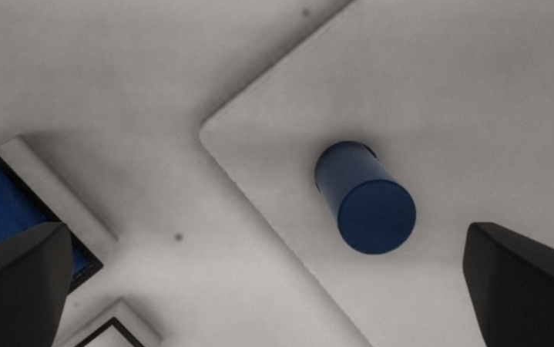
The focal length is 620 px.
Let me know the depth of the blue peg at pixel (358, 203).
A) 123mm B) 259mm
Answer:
A
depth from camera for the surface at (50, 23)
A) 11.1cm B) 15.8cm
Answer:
B
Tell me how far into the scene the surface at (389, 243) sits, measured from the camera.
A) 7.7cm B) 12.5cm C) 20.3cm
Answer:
B
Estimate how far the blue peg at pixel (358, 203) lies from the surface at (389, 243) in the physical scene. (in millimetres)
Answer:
11mm
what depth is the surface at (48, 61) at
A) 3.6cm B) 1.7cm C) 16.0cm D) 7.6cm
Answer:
C
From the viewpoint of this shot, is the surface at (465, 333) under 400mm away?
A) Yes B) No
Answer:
A
